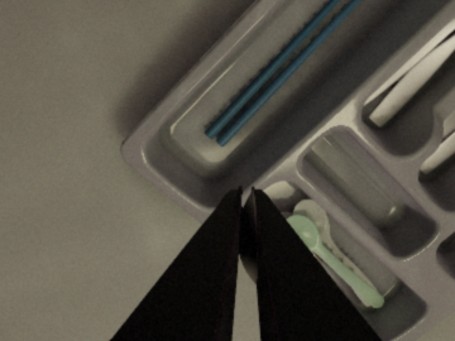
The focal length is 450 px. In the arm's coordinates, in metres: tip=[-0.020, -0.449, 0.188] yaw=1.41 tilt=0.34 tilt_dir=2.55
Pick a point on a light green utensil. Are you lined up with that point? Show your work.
Light green utensil: pixel (309, 231)
Spot straight below the gripper: (207, 86)
Offset right in the picture: about 0.075 m
Offset up in the picture: about -0.114 m
Picture right, in the arm's axes = (cos(yaw), sin(yaw)) = (cos(1.41), sin(1.41)) = (0.160, 0.987)
Picture up, in the arm's axes = (-sin(yaw), cos(yaw)) = (-0.987, 0.160)
Move = offset right * picture right + offset up * picture up = 0.075 * (0.160, 0.987) + (-0.114) * (-0.987, 0.160) = (0.125, 0.056) m
Target = tip + move = (-0.020, -0.449) + (0.125, 0.056) = (0.105, -0.393) m
Length of the move = sqrt(0.125^2 + 0.056^2) = 0.137 m
Lined up (within 0.02 m)? 0.137 >= 0.02, so no
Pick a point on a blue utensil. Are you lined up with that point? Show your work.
Blue utensil: pixel (242, 118)
Spot straight below the gripper: (207, 86)
Offset right in the picture: about 0.023 m
Offset up in the picture: about -0.022 m
Picture right, in the arm's axes = (cos(yaw), sin(yaw)) = (cos(1.41), sin(1.41)) = (0.160, 0.987)
Picture up, in the arm's axes = (-sin(yaw), cos(yaw)) = (-0.987, 0.160)
Move = offset right * picture right + offset up * picture up = 0.023 * (0.160, 0.987) + (-0.022) * (-0.987, 0.160) = (0.025, 0.019) m
Target = tip + move = (-0.020, -0.449) + (0.025, 0.019) = (0.005, -0.430) m
Length of the move = sqrt(0.025^2 + 0.019^2) = 0.031 m
Lined up (within 0.02 m)? 0.031 >= 0.02, so no
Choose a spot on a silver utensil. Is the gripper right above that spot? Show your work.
Silver utensil: pixel (382, 111)
Spot straight below the gripper: (207, 86)
Offset right in the picture: about 0.131 m
Offset up in the picture: about -0.022 m
Picture right, in the arm's axes = (cos(yaw), sin(yaw)) = (cos(1.41), sin(1.41)) = (0.160, 0.987)
Picture up, in the arm's axes = (-sin(yaw), cos(yaw)) = (-0.987, 0.160)
Move = offset right * picture right + offset up * picture up = 0.131 * (0.160, 0.987) + (-0.022) * (-0.987, 0.160) = (0.043, 0.126) m
Target = tip + move = (-0.020, -0.449) + (0.043, 0.126) = (0.023, -0.323) m
Length of the move = sqrt(0.043^2 + 0.126^2) = 0.133 m
Lined up (within 0.02 m)? 0.133 >= 0.02, so no
